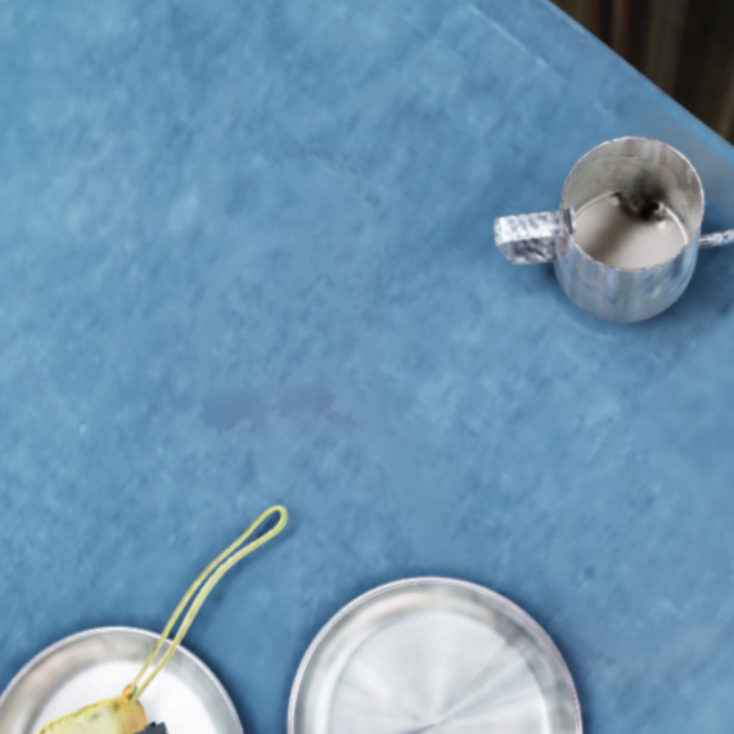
straight-line distance the metal plate at (455, 705) to the silver metal pouring kettle at (640, 219):
254mm
camera range to the point at (679, 451):
485mm
the point at (679, 451) ↔ the point at (433, 606) distance:
140mm
point-to-point distance the point at (505, 356)–the point at (338, 604):
148mm
